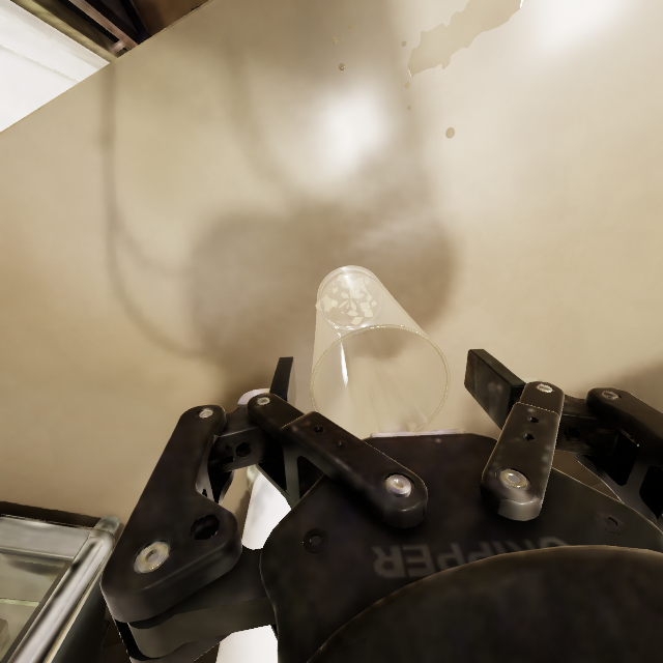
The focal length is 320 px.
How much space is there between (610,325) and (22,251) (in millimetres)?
573

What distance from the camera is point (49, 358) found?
0.32 meters

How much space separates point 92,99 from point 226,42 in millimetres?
109

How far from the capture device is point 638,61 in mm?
244

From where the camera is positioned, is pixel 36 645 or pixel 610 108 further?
pixel 36 645

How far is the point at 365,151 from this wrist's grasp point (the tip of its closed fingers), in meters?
0.18

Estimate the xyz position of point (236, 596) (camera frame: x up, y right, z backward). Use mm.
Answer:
(-51, -18, -62)

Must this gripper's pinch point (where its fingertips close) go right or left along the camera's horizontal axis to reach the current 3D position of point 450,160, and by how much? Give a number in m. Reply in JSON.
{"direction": "right", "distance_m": 0.075}

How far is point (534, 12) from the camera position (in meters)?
0.23

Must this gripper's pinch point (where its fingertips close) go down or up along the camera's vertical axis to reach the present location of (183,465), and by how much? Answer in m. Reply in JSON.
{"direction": "down", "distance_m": 0.021}

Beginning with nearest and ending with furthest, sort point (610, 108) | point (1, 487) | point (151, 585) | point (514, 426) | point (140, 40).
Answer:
1. point (151, 585)
2. point (514, 426)
3. point (610, 108)
4. point (1, 487)
5. point (140, 40)

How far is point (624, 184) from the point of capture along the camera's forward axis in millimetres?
280

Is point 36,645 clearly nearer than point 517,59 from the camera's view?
No

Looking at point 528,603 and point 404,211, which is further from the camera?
point 404,211

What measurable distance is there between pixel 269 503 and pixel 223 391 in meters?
0.12

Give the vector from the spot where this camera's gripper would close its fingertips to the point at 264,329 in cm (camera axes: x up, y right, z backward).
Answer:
(1.5, -9.1, -15.0)

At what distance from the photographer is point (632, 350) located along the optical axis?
35.0 centimetres

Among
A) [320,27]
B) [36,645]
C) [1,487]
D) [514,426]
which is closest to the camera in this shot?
[514,426]

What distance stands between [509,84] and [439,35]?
0.07m

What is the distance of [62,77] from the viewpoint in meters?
0.55

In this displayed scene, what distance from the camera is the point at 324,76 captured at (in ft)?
0.78

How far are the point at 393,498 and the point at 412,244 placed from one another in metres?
0.26

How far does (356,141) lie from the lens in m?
0.26

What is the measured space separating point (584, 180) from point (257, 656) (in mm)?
437

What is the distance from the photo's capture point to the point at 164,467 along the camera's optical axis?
0.269 ft

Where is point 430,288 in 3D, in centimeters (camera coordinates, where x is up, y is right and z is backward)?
(4.2, 9.6, -31.0)

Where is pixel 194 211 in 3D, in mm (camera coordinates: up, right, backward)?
(103, -118, -272)
